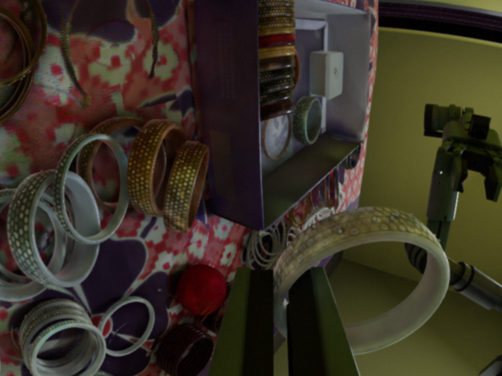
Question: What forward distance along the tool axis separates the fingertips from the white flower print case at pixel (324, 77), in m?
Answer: 0.35 metres

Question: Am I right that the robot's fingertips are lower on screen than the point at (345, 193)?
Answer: yes

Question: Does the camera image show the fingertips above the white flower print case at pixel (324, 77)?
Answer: no

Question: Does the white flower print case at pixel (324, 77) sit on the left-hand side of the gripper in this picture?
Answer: no

